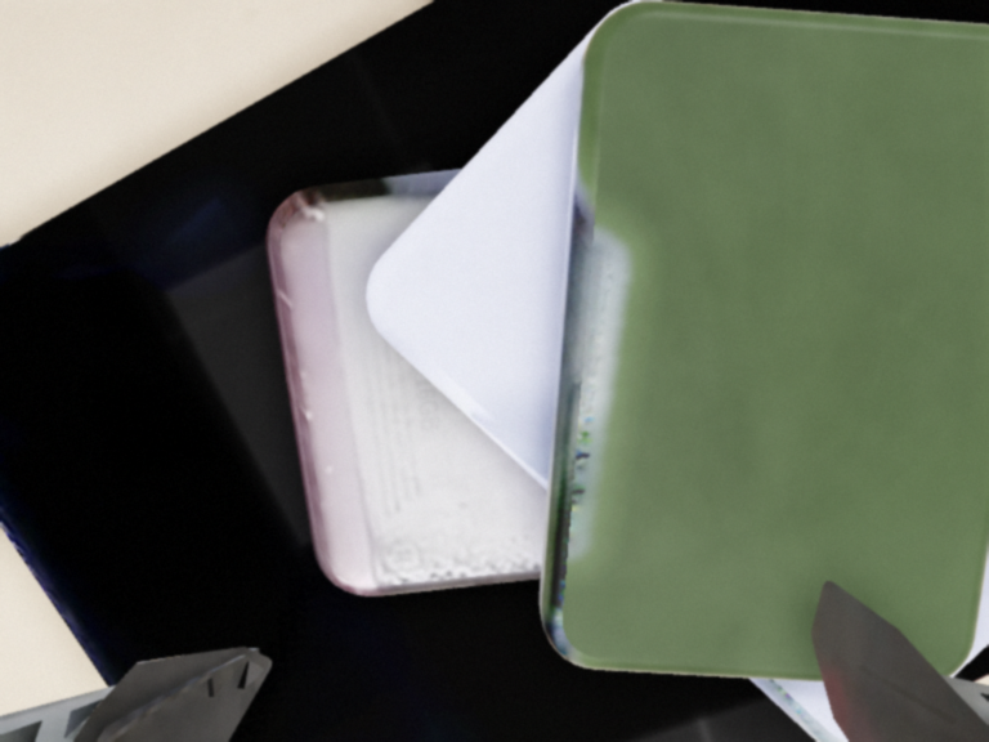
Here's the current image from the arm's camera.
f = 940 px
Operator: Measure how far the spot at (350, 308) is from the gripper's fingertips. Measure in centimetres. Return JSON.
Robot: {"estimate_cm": 6.0}
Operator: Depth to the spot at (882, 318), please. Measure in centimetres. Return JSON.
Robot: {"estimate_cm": 13.3}
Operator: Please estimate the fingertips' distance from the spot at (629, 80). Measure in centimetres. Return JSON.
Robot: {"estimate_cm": 7.6}
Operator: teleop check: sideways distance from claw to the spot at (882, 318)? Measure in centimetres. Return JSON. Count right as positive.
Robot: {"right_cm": 4.9}
